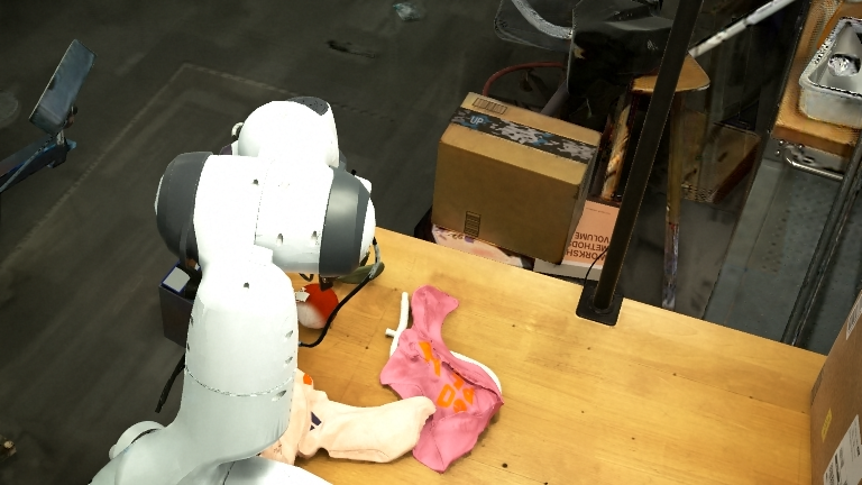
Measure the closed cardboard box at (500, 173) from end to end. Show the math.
Actual span ≈ 35.8 cm
Edges: (437, 154), (585, 200)
Apparent span = sqrt((585 - 437)^2 + (200 - 154)^2) = 155 px
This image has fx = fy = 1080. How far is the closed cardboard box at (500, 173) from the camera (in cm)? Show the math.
Distance = focal length * actual span / apparent span = 1080 * 35.8 / 155 = 249.4 cm
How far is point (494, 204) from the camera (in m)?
2.48
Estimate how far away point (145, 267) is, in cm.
318.2
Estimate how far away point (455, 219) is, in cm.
255.7
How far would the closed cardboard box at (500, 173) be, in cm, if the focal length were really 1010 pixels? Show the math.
Distance = focal length * actual span / apparent span = 1010 * 35.8 / 155 = 233.3 cm
